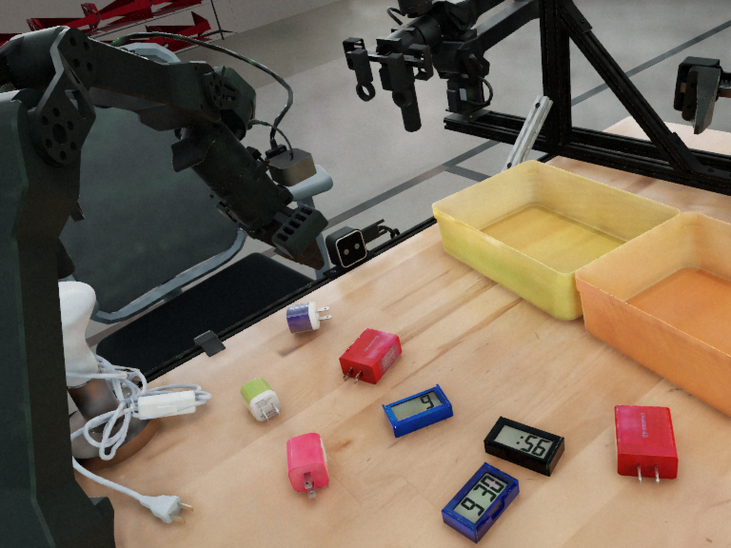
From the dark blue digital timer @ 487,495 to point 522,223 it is 46.9 centimeters.
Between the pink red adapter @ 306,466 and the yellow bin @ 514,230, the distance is 47.3 centimeters.
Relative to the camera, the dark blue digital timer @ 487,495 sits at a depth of 51.8 centimeters.
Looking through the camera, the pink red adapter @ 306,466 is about 55.8 centimeters away.
